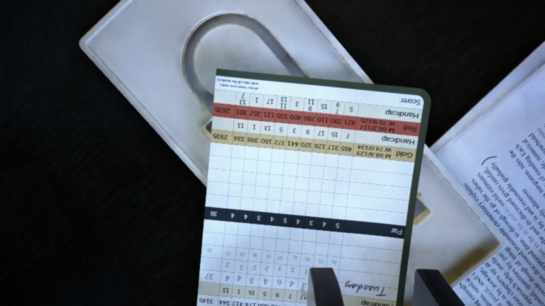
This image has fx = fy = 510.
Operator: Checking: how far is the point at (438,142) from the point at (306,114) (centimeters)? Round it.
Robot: Straight line: 7 centimeters.
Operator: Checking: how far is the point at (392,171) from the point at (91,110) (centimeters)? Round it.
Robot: Straight line: 15 centimeters.
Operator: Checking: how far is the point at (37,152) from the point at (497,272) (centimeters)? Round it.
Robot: Straight line: 24 centimeters.
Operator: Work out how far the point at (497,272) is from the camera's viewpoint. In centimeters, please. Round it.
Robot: Close to 26 centimeters.
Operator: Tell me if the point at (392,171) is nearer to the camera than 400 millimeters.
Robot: Yes
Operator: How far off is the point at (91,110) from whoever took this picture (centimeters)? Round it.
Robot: Roughly 26 centimeters.
